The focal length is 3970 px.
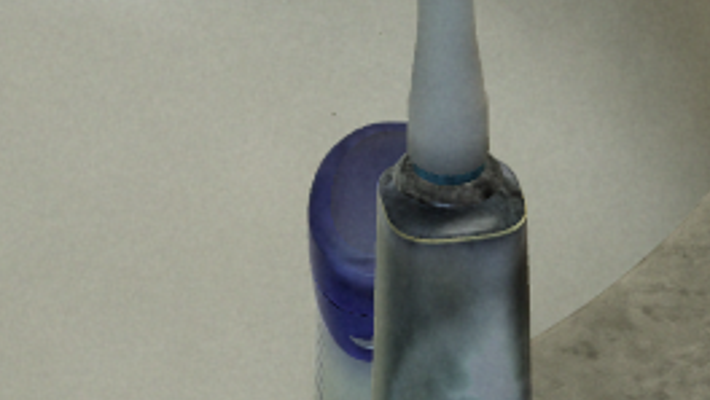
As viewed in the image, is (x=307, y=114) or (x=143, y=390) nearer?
(x=143, y=390)

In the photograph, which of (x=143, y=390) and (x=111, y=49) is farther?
(x=111, y=49)

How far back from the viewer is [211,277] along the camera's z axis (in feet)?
3.579

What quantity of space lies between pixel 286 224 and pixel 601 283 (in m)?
0.090

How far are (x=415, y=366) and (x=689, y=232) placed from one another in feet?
0.966

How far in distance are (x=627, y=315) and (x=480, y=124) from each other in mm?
278

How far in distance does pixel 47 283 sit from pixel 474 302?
50.6 centimetres

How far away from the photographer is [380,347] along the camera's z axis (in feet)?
1.971

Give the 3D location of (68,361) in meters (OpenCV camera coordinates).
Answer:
(-0.076, 0.043, 1.055)

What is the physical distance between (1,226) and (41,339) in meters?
0.051

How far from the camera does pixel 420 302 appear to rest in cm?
58.6

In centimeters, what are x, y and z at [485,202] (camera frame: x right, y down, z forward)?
(1.9, 0.0, 58.6)

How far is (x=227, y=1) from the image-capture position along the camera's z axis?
3.843 feet

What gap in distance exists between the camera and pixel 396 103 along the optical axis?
1.151 m

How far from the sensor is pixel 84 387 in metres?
1.047

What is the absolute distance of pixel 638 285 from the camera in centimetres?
86.3

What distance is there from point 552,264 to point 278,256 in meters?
0.076

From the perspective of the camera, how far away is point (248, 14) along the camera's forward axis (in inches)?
46.04

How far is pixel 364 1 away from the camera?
3.839 feet

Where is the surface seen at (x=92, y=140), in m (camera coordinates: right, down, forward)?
(-0.075, -0.017, 1.134)
